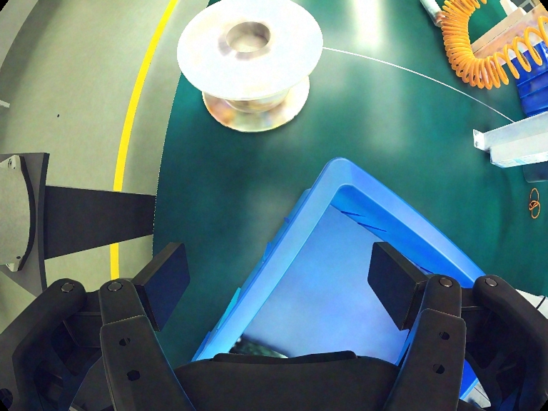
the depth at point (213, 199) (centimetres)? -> Approximately 31.8cm
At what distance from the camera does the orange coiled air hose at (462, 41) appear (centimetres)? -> Approximately 26.0cm
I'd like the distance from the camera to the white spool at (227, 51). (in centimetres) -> Approximately 20.4cm
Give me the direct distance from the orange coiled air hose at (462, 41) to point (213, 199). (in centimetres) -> Approximately 55.4cm
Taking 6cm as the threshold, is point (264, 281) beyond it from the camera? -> Yes
